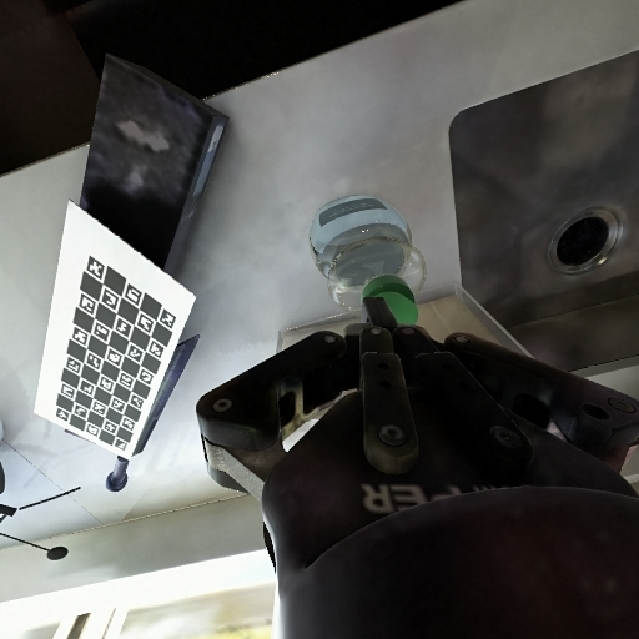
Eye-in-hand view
- Gripper aimed at the point at (406,169), within 5 cm?
A: Yes
B: No
- B
- Say the move that gets the fingers lined up with the checkerboard board at (130,367).
A: left: 23.7 cm, down: 14.0 cm
B: right: 23.7 cm, down: 14.0 cm
C: right: 23.7 cm, up: 14.0 cm
D: left: 23.7 cm, up: 14.0 cm
- A
- Work out how much the end effector should move sideways and vertically to point at the dish soap bottle at (351,260).
- Left: 0.6 cm, up: 1.4 cm.
- How far are the gripper fingertips from the point at (172,234)?
A: 23.0 cm
B: 46.3 cm
- A
- Distance from the end of the fingers to the point at (433,260), please.
A: 8.8 cm
B: 5.1 cm
C: 15.4 cm
D: 26.9 cm
- D
- Tool tip moves 2 cm along its heading. Still short of the dish soap bottle at (351,260) afterwards?
A: Yes
B: No
- A
